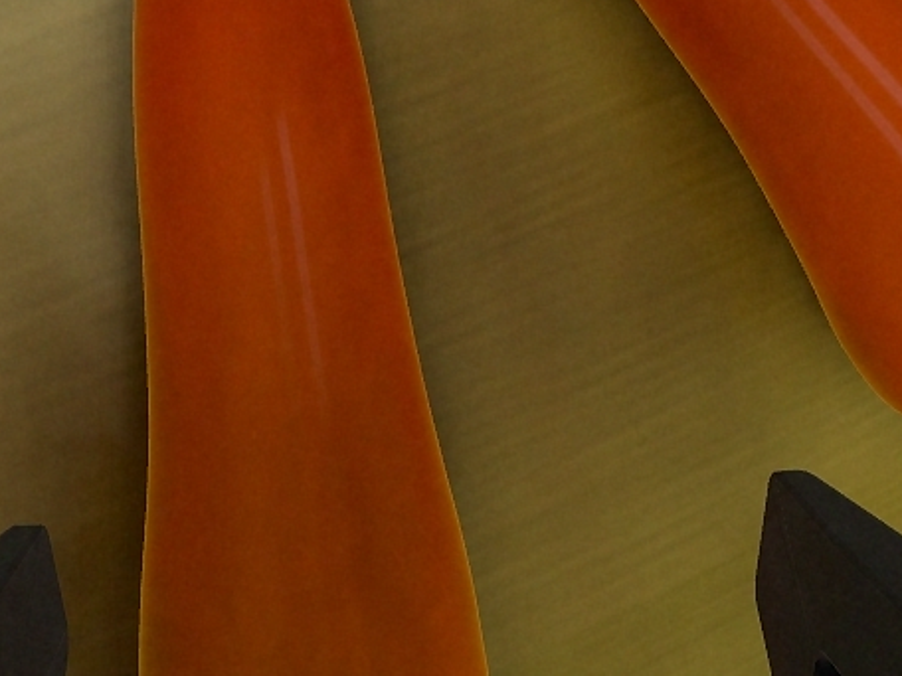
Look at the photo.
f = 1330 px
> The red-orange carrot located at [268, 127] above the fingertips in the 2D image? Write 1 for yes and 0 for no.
1.
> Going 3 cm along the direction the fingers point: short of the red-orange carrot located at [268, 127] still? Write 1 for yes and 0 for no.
1
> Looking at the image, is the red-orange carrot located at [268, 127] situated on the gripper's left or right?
Left.
